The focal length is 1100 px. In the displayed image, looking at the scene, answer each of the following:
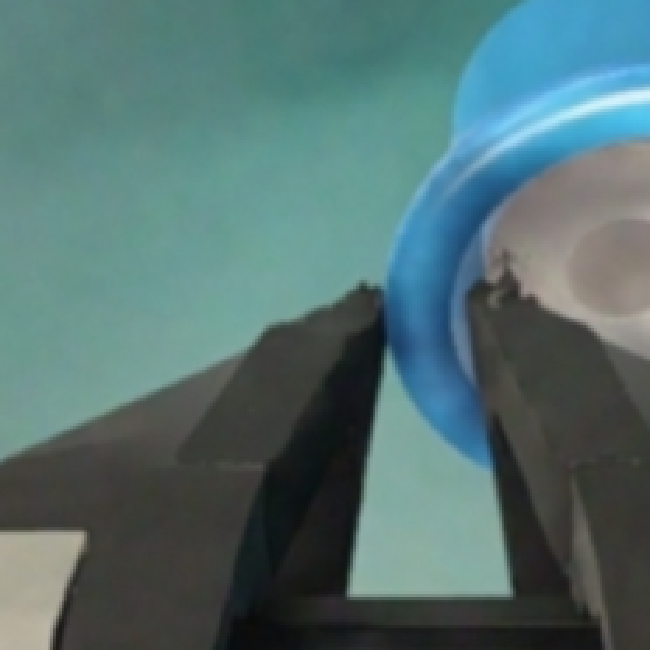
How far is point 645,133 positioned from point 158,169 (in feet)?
0.775

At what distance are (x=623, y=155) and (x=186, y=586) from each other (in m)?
0.105

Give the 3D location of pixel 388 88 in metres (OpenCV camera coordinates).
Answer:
(0.020, -0.075, 0.356)

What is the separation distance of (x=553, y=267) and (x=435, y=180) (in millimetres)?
35

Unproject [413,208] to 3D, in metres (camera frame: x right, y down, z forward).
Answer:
(0.012, -0.016, 0.150)

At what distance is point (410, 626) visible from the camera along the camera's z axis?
9.0 cm

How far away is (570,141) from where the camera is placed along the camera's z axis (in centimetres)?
14.1

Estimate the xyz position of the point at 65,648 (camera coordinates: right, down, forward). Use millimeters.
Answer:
(-19, 23, 78)

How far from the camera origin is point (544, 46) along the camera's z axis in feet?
0.577

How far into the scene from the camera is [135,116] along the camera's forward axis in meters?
0.355

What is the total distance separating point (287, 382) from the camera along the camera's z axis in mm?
116

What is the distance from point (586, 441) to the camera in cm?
9.3

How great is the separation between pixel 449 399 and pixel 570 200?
3.5 cm

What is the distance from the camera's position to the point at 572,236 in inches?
6.67

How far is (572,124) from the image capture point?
13.9cm

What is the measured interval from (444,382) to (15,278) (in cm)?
22.4

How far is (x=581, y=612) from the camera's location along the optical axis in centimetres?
8.8
